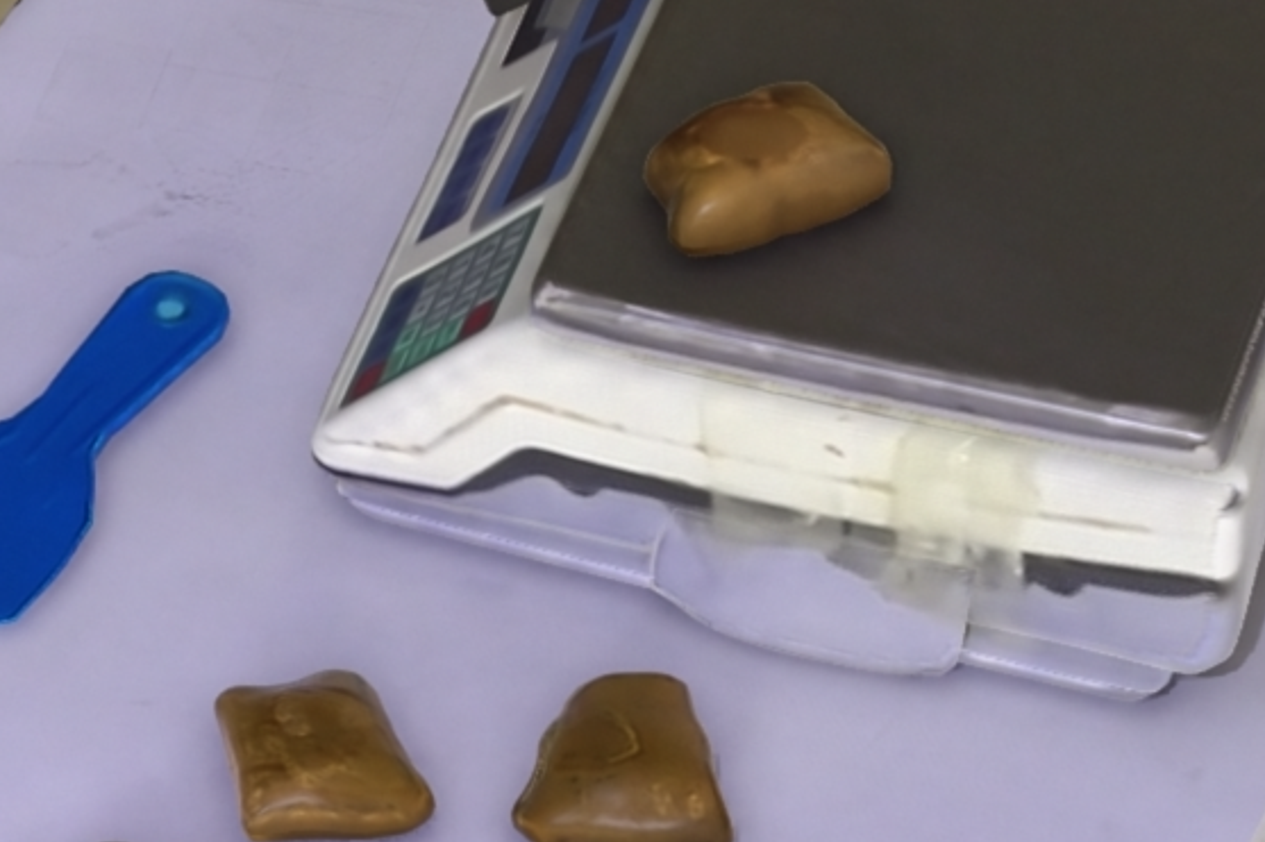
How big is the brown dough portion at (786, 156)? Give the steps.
True span ≈ 7.0 cm
Edges: (661, 203), (862, 129)
Apparent span = √((862 − 661)² + (203 − 129)²) = 214 px
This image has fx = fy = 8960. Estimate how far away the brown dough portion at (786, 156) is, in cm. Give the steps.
Distance = focal length × true span / apparent span = 8960 × 7.0 / 214 = 293.1 cm
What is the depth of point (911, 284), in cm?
290.2
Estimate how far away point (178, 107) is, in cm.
313.3
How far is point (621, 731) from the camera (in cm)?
287.0
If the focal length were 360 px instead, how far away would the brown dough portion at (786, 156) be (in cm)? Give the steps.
Distance = focal length × true span / apparent span = 360 × 7.0 / 214 = 11.8 cm
